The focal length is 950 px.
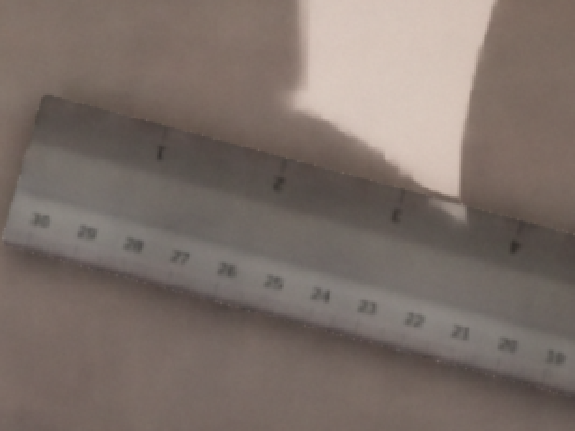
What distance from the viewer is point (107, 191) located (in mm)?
195

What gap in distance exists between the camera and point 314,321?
0.648ft

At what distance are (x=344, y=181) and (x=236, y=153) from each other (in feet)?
0.076

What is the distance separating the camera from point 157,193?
0.643ft

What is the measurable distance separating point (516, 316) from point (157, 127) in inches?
3.30

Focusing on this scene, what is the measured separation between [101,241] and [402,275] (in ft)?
0.205

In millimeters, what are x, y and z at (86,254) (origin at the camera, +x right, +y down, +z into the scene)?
(-41, 8, 193)

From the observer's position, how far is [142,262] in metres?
0.194

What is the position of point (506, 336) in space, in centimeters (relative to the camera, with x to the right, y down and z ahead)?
(4.5, 2.5, 20.2)

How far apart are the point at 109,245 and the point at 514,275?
0.084 metres

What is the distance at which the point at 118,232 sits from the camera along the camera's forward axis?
194 mm

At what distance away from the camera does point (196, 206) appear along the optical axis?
0.197 metres

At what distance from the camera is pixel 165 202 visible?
19.6 cm

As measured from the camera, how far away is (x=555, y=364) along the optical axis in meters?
0.203
